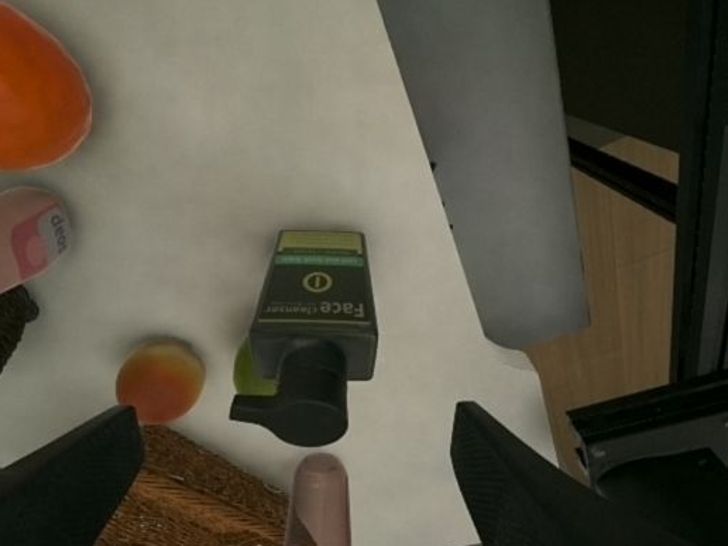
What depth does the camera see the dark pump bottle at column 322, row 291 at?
18.2 centimetres
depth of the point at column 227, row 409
34.7 centimetres
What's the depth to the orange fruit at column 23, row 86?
13.9 centimetres
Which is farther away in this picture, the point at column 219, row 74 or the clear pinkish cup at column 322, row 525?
the clear pinkish cup at column 322, row 525
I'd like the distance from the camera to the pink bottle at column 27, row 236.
18.7 centimetres
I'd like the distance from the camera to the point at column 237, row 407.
12.9 centimetres
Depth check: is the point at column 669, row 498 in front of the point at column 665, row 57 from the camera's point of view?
yes
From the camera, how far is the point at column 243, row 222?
23.5 centimetres
